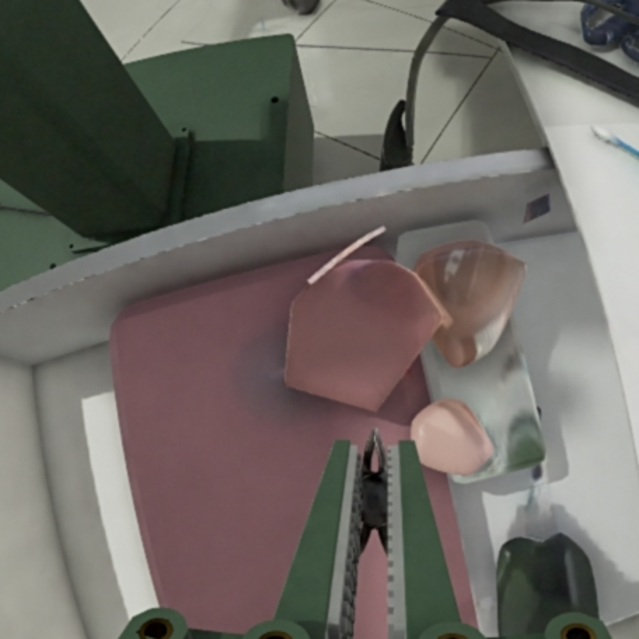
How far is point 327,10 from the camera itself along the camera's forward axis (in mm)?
1141

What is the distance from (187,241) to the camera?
8.56 inches

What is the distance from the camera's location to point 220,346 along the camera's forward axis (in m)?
0.24

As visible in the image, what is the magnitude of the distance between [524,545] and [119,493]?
0.822 ft

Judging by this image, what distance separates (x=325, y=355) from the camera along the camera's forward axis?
20.6cm

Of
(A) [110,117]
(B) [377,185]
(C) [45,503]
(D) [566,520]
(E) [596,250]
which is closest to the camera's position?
(E) [596,250]

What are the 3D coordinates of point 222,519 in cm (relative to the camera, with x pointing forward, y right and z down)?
(22.2, -4.9, 9.4)

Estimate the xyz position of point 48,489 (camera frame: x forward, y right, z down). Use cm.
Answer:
(30.0, -19.5, 11.1)

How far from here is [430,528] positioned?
95 mm

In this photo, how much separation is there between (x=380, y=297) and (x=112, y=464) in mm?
211

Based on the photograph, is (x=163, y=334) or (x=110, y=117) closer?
(x=163, y=334)

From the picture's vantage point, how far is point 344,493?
0.367 feet

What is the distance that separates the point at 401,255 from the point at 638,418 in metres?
0.14

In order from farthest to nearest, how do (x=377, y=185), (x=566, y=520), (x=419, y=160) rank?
(x=419, y=160) > (x=566, y=520) > (x=377, y=185)

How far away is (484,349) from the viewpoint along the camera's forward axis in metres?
0.21

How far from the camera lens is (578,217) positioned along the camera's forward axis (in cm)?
18.9

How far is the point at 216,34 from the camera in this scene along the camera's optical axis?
1168 mm

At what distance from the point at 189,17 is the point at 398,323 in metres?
1.38

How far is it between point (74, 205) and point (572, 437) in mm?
591

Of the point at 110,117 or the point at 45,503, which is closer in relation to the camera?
the point at 45,503

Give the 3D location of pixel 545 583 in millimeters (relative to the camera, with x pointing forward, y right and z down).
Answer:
(222, 121, 143)

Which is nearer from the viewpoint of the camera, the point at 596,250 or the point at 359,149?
the point at 596,250

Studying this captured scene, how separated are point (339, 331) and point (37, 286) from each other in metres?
0.15
